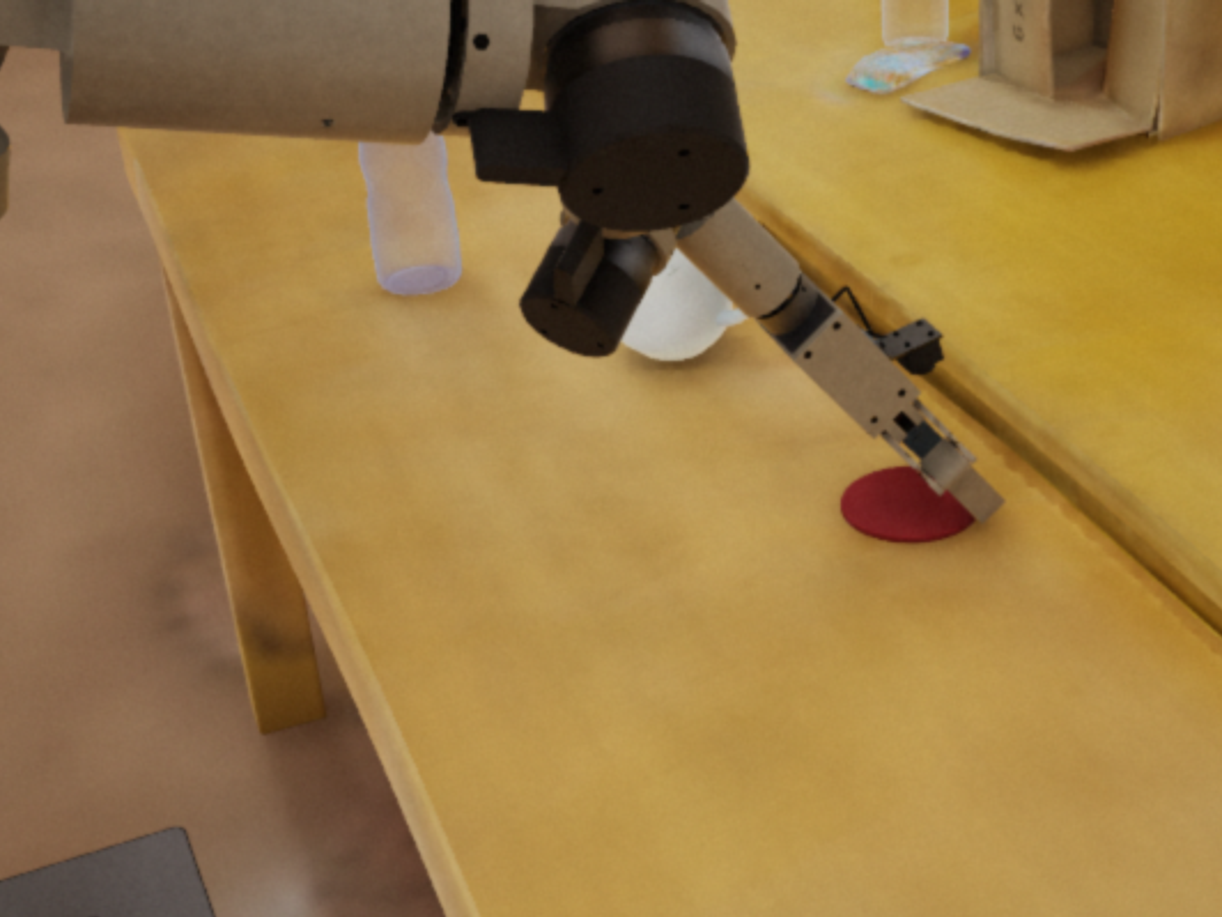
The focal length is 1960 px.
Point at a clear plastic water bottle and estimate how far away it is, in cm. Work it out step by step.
Position in the image: (398, 191)
Edge pixels: (370, 221), (454, 208)
Apparent span = √((454 − 370)² + (221 − 208)²) = 85 px
True span ≈ 6.7 cm
Distance from the camera = focal length × true span / apparent span = 1960 × 6.7 / 85 = 154.5 cm
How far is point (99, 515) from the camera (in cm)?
278.3
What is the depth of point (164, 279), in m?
2.029
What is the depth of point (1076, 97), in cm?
170.9
